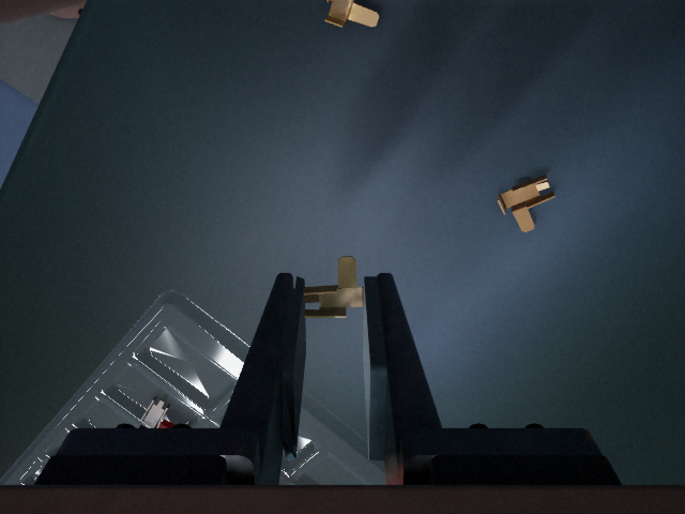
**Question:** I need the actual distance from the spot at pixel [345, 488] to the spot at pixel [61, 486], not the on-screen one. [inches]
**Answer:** Just about 1.3 inches.

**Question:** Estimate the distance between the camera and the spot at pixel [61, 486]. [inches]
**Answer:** Around 3.2 inches.

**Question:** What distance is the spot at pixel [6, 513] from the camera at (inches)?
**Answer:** Approximately 3.0 inches.

